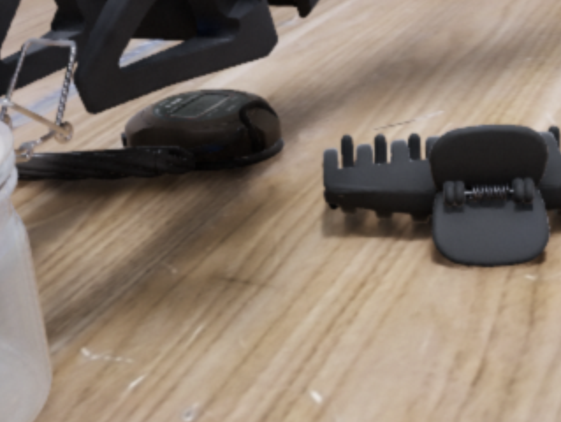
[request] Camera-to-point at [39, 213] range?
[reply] 0.431 metres
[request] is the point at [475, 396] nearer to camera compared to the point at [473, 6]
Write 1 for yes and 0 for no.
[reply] 1
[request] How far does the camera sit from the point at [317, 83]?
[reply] 0.563 metres
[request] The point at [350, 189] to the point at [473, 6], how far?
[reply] 0.345 metres
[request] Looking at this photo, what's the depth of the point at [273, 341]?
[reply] 0.327 metres
